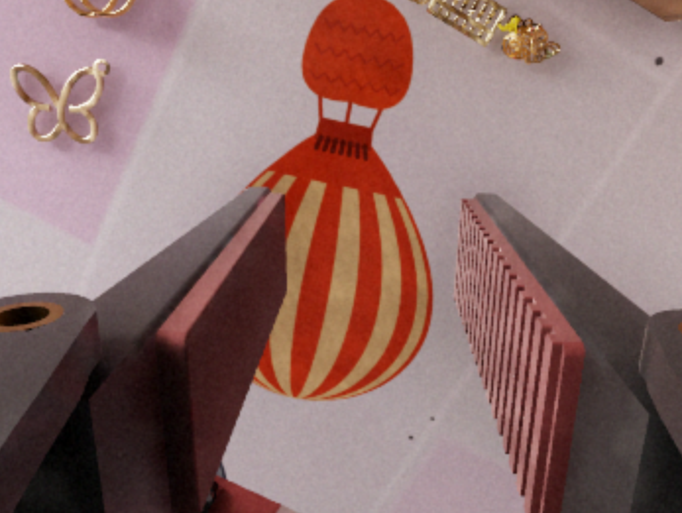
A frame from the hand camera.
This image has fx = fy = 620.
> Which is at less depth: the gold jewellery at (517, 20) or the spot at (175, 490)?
spot at (175, 490)
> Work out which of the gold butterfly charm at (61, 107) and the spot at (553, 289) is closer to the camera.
spot at (553, 289)
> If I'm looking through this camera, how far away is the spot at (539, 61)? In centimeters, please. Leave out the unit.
13.4
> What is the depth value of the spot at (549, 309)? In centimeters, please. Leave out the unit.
6.7
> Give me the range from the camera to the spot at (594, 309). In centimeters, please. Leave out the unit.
6.4
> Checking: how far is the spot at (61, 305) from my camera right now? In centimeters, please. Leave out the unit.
5.1
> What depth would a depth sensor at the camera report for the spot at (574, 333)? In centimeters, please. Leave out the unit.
6.1
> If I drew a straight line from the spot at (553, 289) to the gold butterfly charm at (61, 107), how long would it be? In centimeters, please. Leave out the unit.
12.0
